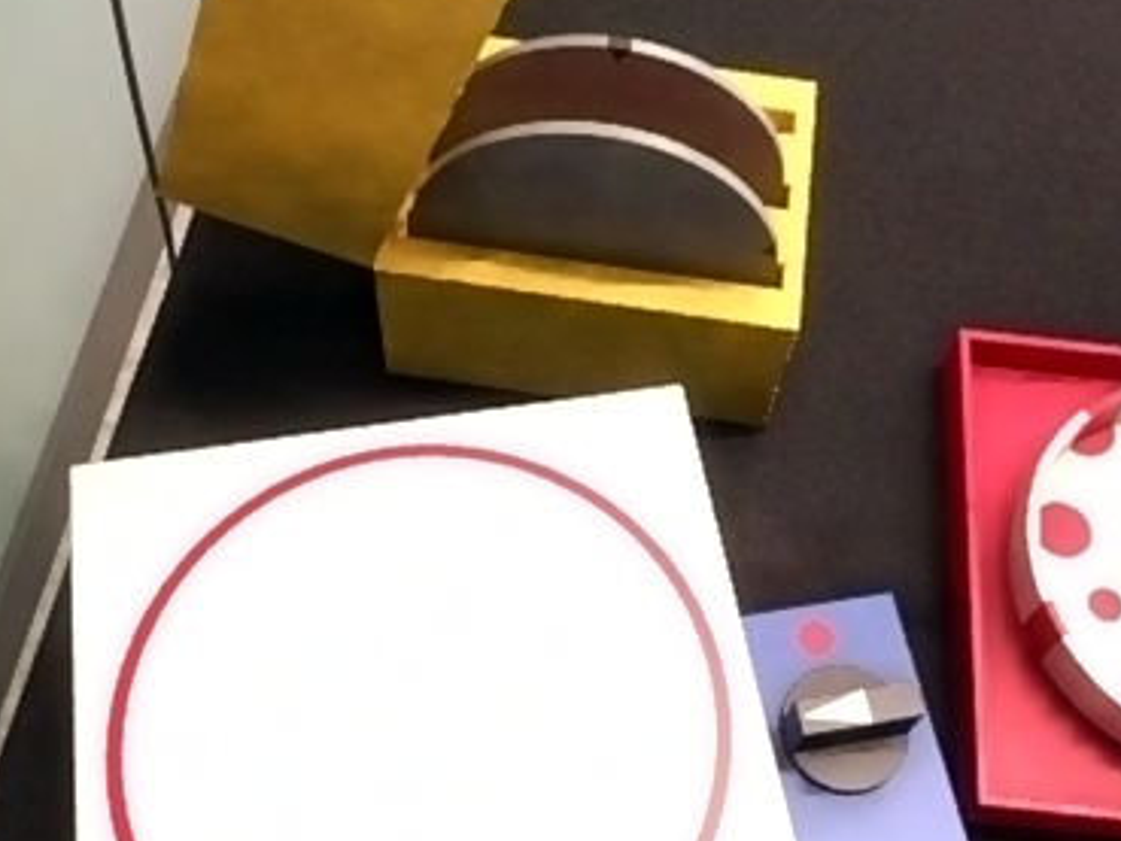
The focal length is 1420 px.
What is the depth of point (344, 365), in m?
0.471
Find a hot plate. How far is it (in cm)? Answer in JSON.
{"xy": [572, 760], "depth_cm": 31.4}
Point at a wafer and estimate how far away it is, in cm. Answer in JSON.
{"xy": [517, 201], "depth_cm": 40.6}
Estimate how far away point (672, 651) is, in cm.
32.7
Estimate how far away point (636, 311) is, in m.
0.420
